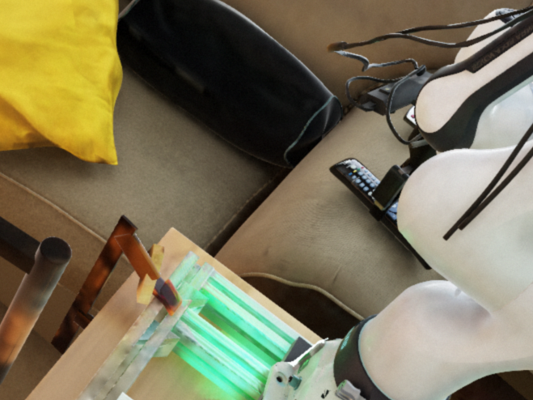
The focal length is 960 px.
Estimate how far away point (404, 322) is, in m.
0.928
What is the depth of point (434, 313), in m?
0.919
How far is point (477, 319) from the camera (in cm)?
90.4
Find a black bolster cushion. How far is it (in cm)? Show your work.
Location: (239, 104)
Edges: (193, 116), (259, 27)
Span in the image = √((259 - 193)² + (116 - 27)²) = 111 px
Physical span ≈ 20.7 cm
Distance from the camera = focal length · physical span / span in the image = 960 · 20.7 / 111 = 179.0 cm
